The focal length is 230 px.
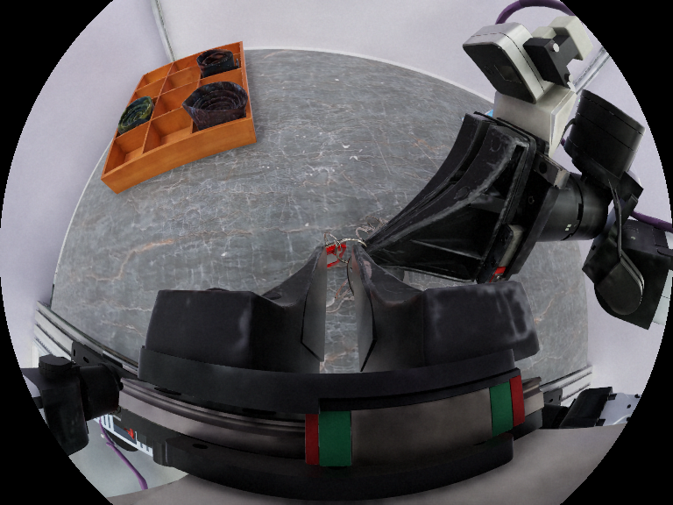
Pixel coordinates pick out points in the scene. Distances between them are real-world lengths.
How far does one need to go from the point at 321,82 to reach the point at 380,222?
1.106ft

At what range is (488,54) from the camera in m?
0.070

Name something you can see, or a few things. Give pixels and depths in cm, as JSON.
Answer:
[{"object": "dark coiled strip", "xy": [204, 107], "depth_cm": 25.4}, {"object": "black coiled strip", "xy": [215, 57], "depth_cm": 29.9}]

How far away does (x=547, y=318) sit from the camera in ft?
0.910

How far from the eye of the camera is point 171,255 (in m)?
0.242

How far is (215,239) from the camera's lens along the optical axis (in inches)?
10.08

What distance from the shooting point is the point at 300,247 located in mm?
266

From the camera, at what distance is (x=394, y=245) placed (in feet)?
0.479

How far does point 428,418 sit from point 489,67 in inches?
6.18

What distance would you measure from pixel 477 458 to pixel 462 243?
139 millimetres

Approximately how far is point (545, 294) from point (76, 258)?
2.676 ft

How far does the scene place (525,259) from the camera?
10.9 cm

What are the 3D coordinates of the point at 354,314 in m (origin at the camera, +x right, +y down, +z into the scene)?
(0.020, 0.068, 0.250)

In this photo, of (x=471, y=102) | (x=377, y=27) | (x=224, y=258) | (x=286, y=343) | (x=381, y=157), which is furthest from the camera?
(x=471, y=102)

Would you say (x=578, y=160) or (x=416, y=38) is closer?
(x=578, y=160)

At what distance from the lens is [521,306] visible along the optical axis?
0.029m

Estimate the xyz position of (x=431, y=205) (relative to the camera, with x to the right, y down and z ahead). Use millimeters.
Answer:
(55, -27, 124)

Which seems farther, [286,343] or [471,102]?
[471,102]
